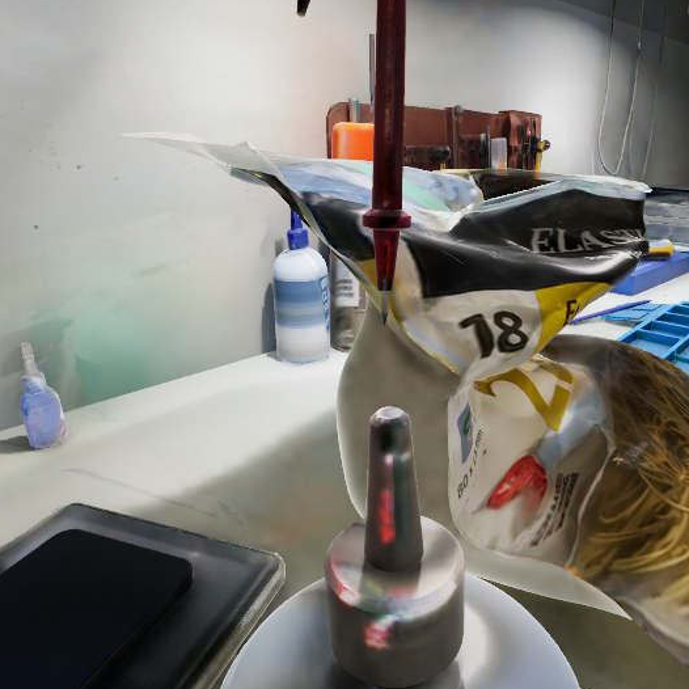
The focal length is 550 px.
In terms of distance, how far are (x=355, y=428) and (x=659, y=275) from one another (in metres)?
0.661

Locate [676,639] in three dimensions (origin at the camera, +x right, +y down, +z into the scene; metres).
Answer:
(0.114, 0.100, 0.190)

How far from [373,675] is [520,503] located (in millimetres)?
145

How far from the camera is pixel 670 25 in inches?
35.77

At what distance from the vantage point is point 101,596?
23.7 centimetres

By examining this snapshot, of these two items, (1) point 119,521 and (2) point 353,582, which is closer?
(2) point 353,582

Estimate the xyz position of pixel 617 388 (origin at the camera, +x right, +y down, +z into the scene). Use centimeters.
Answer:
(14.0, 2.2, 27.6)

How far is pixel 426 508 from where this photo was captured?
20.7cm

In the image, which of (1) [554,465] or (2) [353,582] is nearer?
(2) [353,582]

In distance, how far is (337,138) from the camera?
46.0cm

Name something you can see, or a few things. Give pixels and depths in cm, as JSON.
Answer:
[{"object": "bottle", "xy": [312, 333], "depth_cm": 49.4}]

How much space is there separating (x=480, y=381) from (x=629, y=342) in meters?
0.346

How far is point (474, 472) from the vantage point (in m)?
0.207

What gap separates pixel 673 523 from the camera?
0.688 feet

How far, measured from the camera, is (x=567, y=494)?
215 mm

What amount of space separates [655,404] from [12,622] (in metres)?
0.288

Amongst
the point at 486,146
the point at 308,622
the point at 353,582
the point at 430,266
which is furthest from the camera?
the point at 486,146

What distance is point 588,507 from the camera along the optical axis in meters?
0.214
